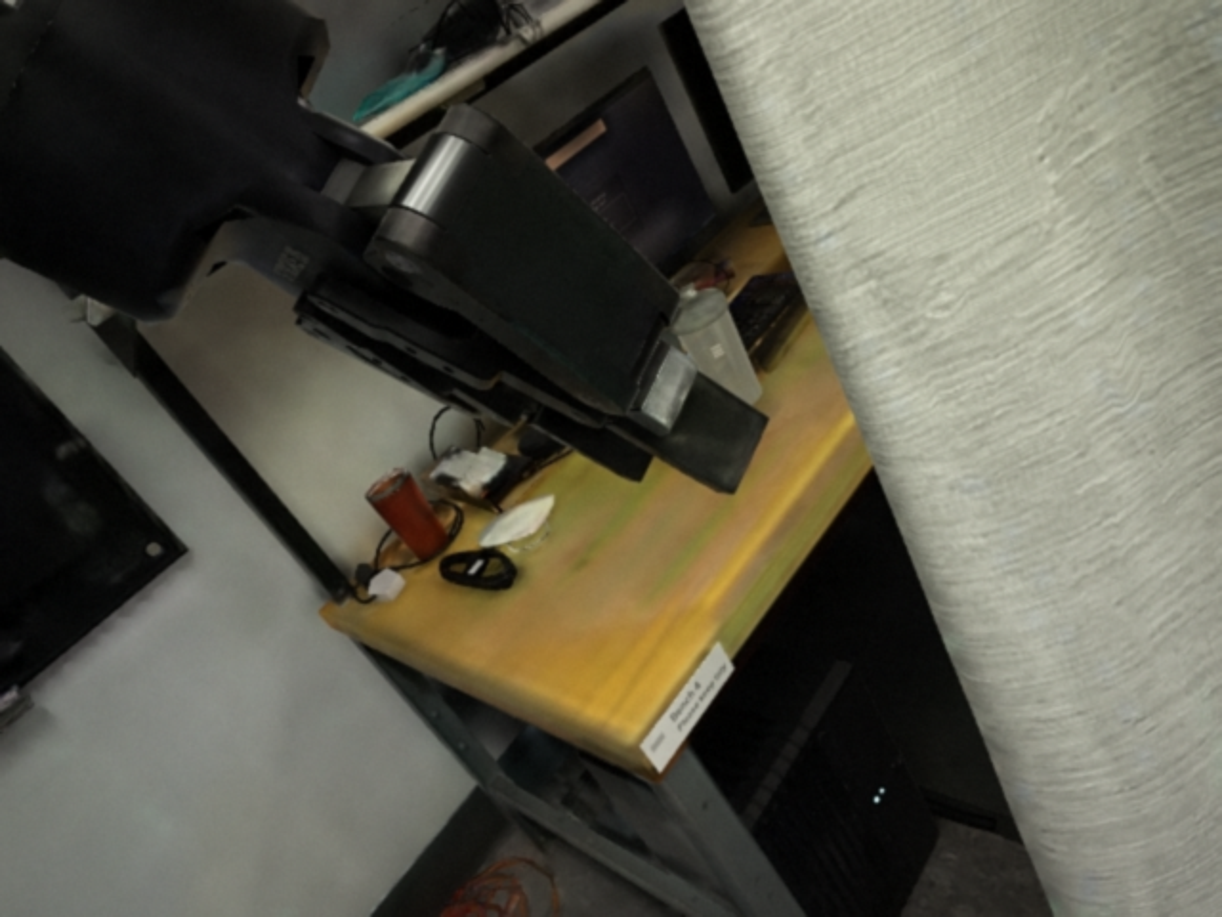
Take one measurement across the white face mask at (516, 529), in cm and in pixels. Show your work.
Actual size ~ 12.4 cm
Edge pixels: (484, 546), (549, 513)
Apparent size = sqrt((549 - 484)**2 + (546 - 513)**2) = 73 px
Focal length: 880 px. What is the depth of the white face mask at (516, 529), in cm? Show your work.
Depth = focal length * actual size / apparent size = 880 * 12.4 / 73 = 149.5 cm
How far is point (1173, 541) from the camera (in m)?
0.276
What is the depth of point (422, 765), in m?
1.882
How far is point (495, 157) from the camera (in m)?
0.142
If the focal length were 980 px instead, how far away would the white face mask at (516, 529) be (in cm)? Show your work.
Depth = focal length * actual size / apparent size = 980 * 12.4 / 73 = 166.5 cm
